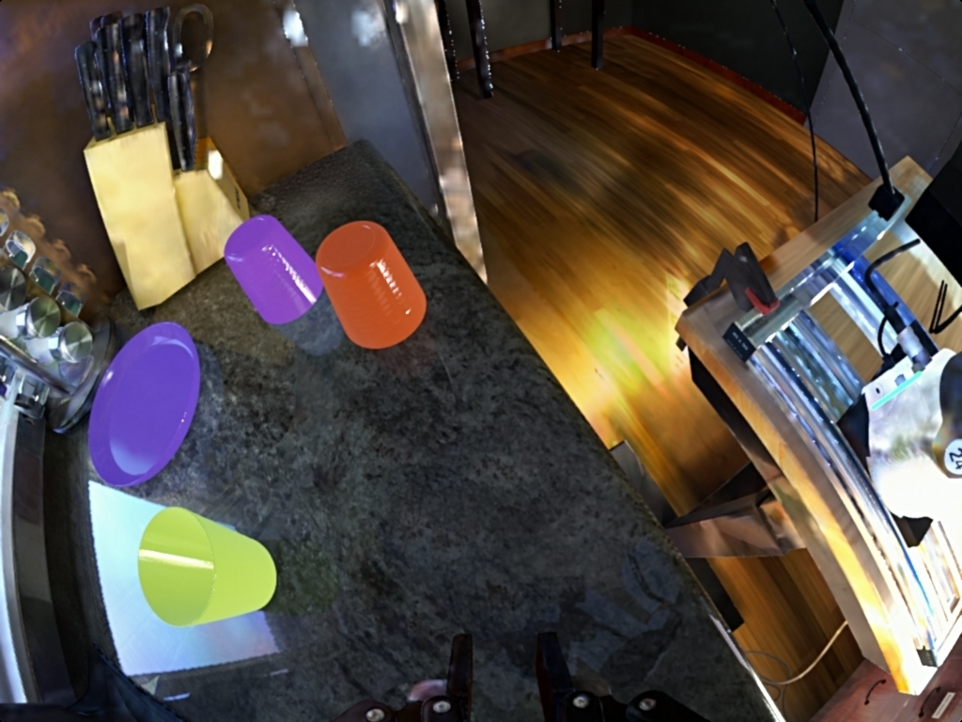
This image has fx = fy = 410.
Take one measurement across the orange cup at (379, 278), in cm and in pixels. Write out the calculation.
Real size: about 6.5 cm
Edges: (331, 303), (407, 265)
Size in the image = sqrt((407 - 331)^2 + (303 - 265)^2) = 85 px
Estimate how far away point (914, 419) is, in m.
0.225
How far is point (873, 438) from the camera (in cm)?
27.8
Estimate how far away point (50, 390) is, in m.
0.324
